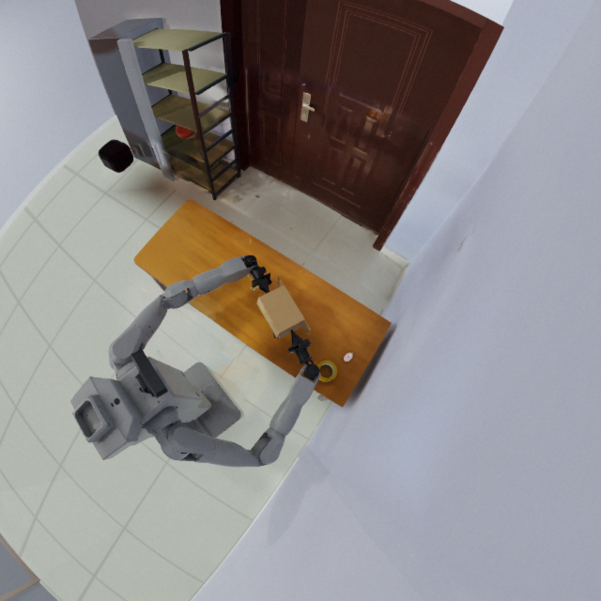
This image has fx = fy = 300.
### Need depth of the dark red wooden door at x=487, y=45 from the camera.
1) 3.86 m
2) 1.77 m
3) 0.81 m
3

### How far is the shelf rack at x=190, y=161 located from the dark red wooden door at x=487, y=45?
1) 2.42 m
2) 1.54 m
1

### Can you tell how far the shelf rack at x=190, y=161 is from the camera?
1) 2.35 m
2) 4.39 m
1

